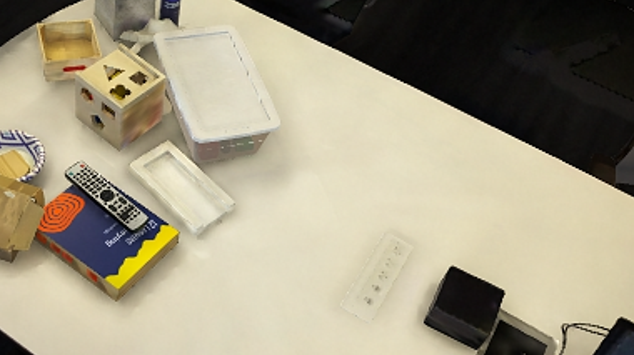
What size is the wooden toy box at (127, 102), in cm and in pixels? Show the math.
Actual size: about 20.2 cm
Edge pixels: (86, 70), (156, 124)
Size in the image = sqrt((156 - 86)^2 + (124 - 70)^2) = 88 px
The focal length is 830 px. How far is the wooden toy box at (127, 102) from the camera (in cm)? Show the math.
Depth = focal length * actual size / size in the image = 830 * 20.2 / 88 = 190.5 cm
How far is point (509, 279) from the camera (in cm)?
180.5
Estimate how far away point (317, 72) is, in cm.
210.1
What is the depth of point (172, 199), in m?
1.758
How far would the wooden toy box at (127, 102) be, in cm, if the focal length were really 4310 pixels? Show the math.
Depth = focal length * actual size / size in the image = 4310 * 20.2 / 88 = 989.3 cm
